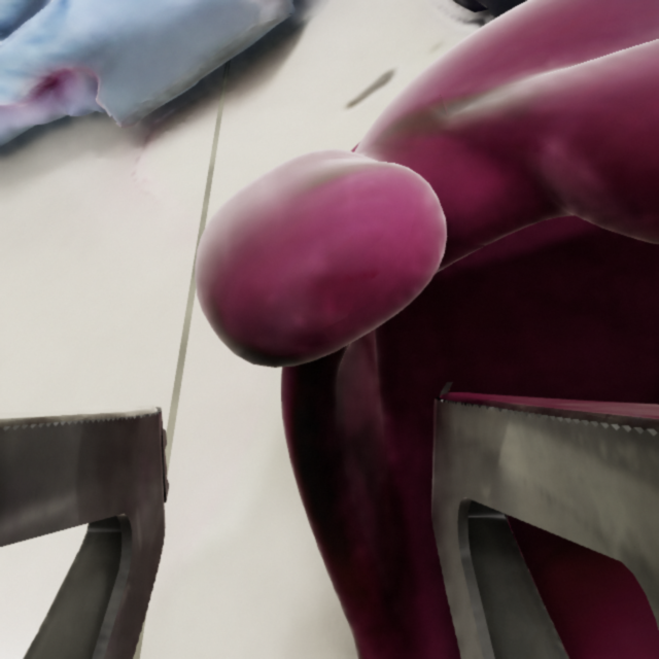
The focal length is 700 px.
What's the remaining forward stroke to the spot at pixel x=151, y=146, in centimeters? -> roughly 18.3 centimeters
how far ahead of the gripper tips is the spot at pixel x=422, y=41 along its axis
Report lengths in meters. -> roughly 0.159 meters
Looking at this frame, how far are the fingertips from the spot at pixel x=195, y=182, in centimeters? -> roughly 15.5 centimeters
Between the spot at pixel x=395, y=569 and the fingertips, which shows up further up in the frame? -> the fingertips
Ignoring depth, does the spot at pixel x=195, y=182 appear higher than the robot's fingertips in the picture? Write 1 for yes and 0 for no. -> 1
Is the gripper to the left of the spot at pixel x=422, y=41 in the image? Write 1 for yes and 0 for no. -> 1
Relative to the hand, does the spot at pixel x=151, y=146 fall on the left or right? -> left
